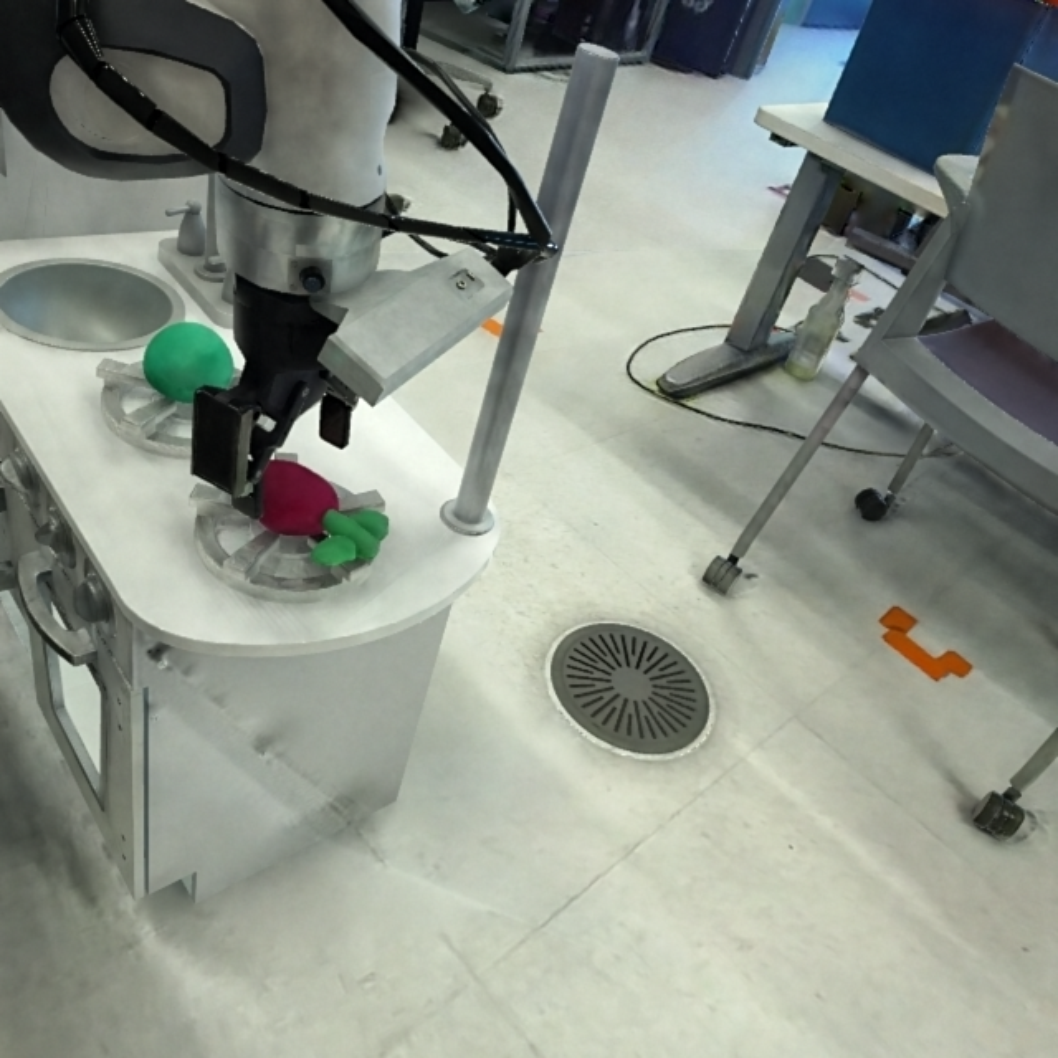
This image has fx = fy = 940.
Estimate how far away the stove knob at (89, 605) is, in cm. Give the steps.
Actual size ≈ 3.2 cm
Opposite edges: (81, 578), (95, 621)
Size in the image = sqrt((95 - 81)^2 + (621 - 578)^2) = 45 px
Depth = focal length * actual size / size in the image = 940 * 3.2 / 45 = 66.8 cm
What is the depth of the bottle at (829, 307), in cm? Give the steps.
Actual size ≈ 28.3 cm
Opposite edges: (796, 376), (854, 259)
Size in the image = sqrt((854 - 796)^2 + (376 - 259)^2) = 131 px
Depth = focal length * actual size / size in the image = 940 * 28.3 / 131 = 203.1 cm
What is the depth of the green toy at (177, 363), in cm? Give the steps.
Actual size ≈ 6.7 cm
Opposite edges: (145, 378), (227, 343)
Size in the image = sqrt((227 - 145)^2 + (378 - 343)^2) = 89 px
Depth = focal length * actual size / size in the image = 940 * 6.7 / 89 = 70.8 cm
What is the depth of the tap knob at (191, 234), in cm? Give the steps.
Actual size ≈ 4.9 cm
Opposite edges: (182, 206), (198, 255)
Size in the image = sqrt((198 - 182)^2 + (255 - 206)^2) = 52 px
Depth = focal length * actual size / size in the image = 940 * 4.9 / 52 = 88.6 cm
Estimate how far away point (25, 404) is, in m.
0.729
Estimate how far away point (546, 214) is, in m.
0.589
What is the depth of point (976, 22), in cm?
142.9
